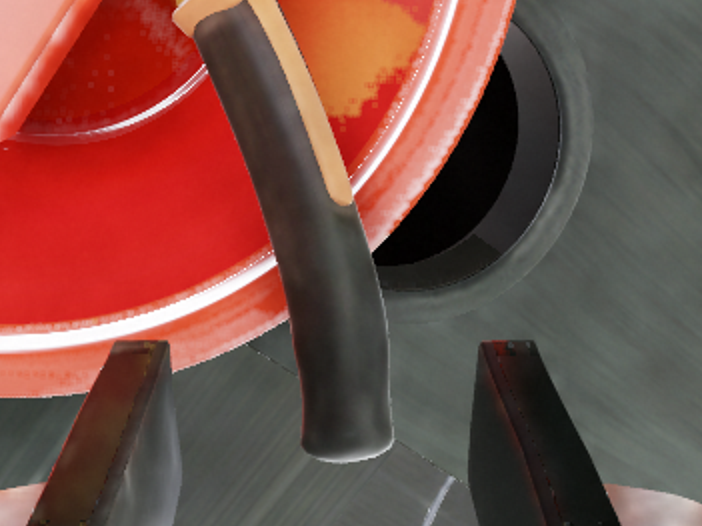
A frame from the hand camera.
**Question:** By how much, and which way, is the pliers off to the side of the gripper?
**Answer:** 1 millimeter to the left.

**Question:** By how much, and which way, is the surface at x=351, y=253 off to the side of the gripper?
**Answer:** 5 millimeters to the right.

**Question:** The pliers: how far in front of the fingers, along the direction the hand points?
1: 20 millimeters
2: 35 millimeters
3: 12 millimeters
**Answer:** 2: 35 millimeters

**Question:** Along the line the hand is pointing, how far ahead of the fingertips does the surface at x=351, y=253 lie?
1: 25 millimeters
2: 35 millimeters
3: 50 millimeters
**Answer:** 2: 35 millimeters

